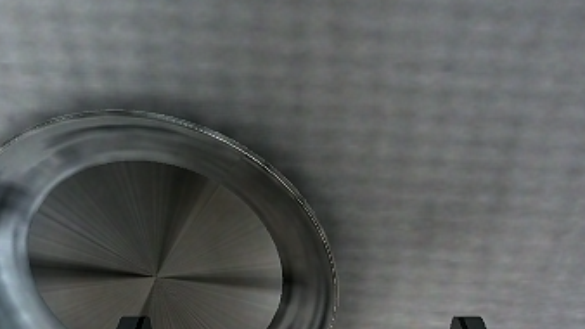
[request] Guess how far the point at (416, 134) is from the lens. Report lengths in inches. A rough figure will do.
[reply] 7
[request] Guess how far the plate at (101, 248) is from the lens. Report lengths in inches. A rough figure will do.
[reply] 7
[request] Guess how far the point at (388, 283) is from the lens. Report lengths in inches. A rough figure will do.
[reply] 8
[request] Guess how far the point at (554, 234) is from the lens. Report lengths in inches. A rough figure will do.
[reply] 7
